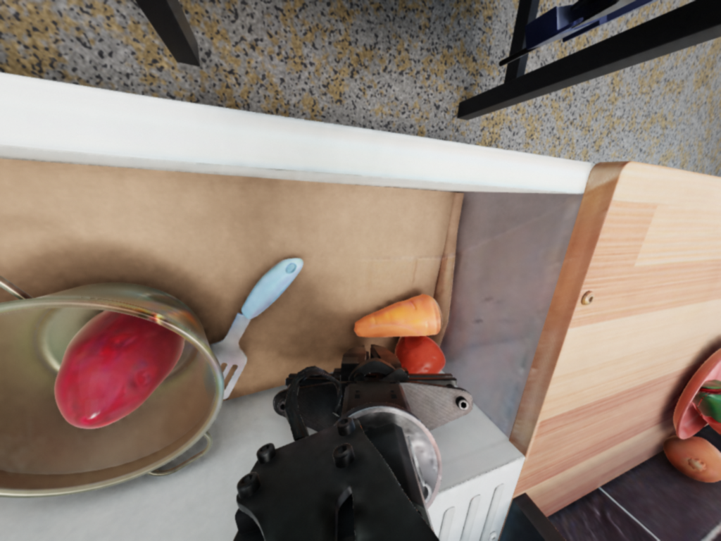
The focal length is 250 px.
Q: For this image, is the camera closer to the surface at (515, 360) or not, when compared with the dark red rounded toy at (127, 370)?
A: No
Q: Estimate the depth separation of the orange carrot at (402, 315) relative to the surface at (239, 305). Answer in inches.
A: 1.2 inches
Q: what depth is the surface at (169, 423) at
Answer in inches.
A: 5.1 inches
Q: Report the depth value at the surface at (40, 353). Answer in inches.
A: 4.7 inches
Q: distance from camera to the surface at (113, 33)? Answer in inches.
A: 15.6 inches
